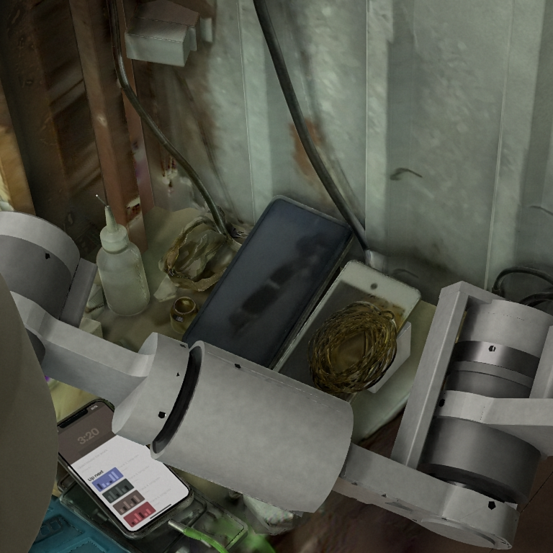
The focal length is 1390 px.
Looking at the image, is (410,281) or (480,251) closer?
(480,251)

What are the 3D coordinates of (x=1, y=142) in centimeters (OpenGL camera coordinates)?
(-20.4, 10.0, -103.6)

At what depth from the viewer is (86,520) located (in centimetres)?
106.1

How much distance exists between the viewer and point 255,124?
3.773ft

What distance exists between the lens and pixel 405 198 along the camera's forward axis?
1.13 metres

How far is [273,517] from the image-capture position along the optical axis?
41.38 inches

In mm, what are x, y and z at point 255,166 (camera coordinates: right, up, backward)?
(-18, 94, -1188)

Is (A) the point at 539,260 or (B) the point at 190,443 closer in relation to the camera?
(B) the point at 190,443

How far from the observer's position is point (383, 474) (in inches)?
31.07

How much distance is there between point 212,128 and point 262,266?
0.13 metres

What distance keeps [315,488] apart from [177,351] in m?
0.11

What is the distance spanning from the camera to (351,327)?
111.8cm

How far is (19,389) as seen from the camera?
8.22 inches

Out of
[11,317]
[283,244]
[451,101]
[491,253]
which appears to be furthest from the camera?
[283,244]

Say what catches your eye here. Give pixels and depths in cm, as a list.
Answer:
- dark rectangular slab (281, 255): 116.9 cm
- thin dark cable (155, 132): 113.4 cm
- white nozzle bottle (132, 300): 119.7 cm

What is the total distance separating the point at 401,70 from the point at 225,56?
173 millimetres

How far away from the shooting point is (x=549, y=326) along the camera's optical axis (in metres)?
0.83
